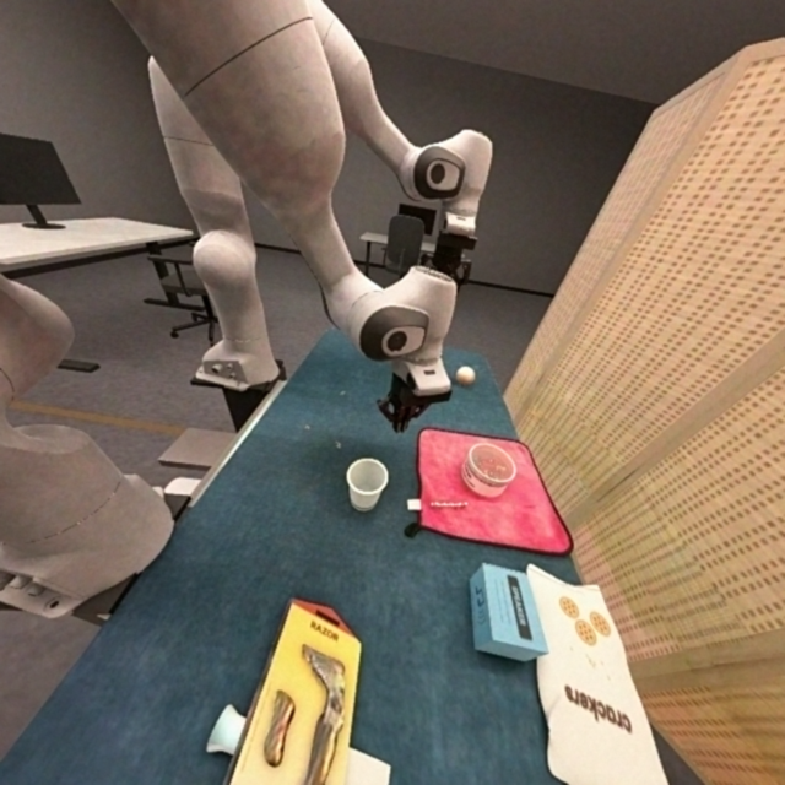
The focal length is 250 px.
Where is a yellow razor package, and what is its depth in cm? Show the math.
Position in the image: (315, 750)
Edges: (257, 688), (351, 722)
Apparent size = √((351 - 257)² + (722 - 688)²) = 100 px
True size ≈ 11.8 cm
Distance from the camera = focal length × true size / apparent size = 250 × 11.8 / 100 = 29.5 cm
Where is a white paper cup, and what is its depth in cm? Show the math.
Position in the image: (371, 475)
Edges: (367, 458), (367, 509)
Apparent size = 509 - 458 = 51 px
True size ≈ 10.0 cm
Distance from the camera = focal length × true size / apparent size = 250 × 10.0 / 51 = 49.0 cm
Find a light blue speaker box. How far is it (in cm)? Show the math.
Position in the image: (503, 621)
Edges: (472, 614), (537, 609)
Apparent size = √((537 - 472)² + (614 - 609)²) = 65 px
True size ≈ 9.6 cm
Distance from the camera = focal length × true size / apparent size = 250 × 9.6 / 65 = 36.9 cm
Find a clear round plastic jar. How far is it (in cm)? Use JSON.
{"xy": [474, 483], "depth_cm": 56.4}
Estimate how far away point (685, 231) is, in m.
0.79
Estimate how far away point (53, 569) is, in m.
0.30
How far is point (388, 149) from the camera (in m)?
0.58
